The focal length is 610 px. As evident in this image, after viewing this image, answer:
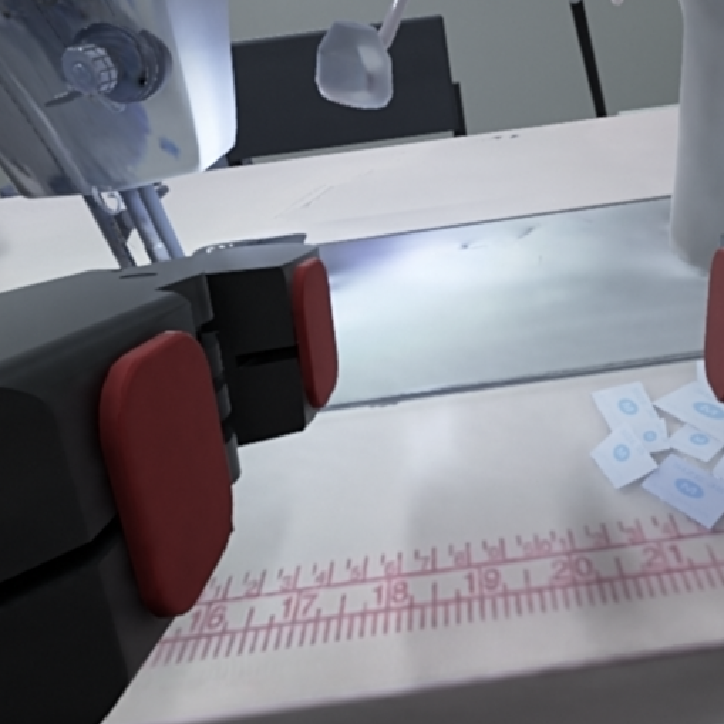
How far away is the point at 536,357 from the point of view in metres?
0.24

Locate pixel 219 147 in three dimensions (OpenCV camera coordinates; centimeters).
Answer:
(-5.5, -9.2, 29.0)

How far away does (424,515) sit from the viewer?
18.9 cm

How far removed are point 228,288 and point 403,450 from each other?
0.346ft

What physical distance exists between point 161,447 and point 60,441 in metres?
0.01

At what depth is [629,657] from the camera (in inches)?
5.22

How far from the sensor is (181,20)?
244mm

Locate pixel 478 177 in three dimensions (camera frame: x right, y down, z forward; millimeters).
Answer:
(96, -141, 467)

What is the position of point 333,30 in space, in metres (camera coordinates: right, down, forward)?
(-0.006, -0.127, 0.249)

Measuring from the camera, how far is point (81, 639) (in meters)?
0.07

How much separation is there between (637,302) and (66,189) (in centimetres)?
24.7

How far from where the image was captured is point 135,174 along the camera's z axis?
0.28 m

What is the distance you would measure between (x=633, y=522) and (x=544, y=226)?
0.23m

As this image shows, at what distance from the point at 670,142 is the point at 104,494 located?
50.4 cm

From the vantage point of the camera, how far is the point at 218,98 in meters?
0.28

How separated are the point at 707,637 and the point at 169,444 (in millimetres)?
128

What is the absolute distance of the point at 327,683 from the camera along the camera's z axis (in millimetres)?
152

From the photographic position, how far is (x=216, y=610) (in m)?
0.18
